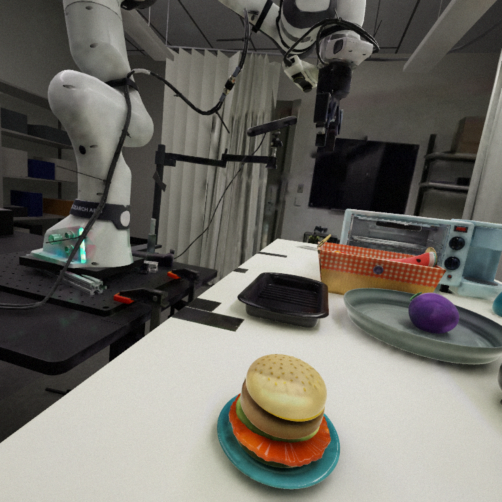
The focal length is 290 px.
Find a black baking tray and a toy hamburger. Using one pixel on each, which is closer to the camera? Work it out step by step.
Black baking tray: at (294, 303), depth: about 56.5 cm
Toy hamburger: at (263, 427), depth: about 20.2 cm
Compare the depths: 20.2 < 56.5
Closer to the camera: toy hamburger
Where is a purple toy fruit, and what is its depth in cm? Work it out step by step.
Position in the image: (436, 317)
Opposite edges: (432, 333), (434, 292)
Apparent size = sqrt((434 - 432)^2 + (333 - 292)^2) = 41 px
Real size: about 6.9 cm
Distance from the camera = focal length * real size / apparent size = 290 * 6.9 / 41 = 48.8 cm
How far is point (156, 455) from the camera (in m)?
0.21
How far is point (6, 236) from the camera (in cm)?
100.8
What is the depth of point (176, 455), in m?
0.21
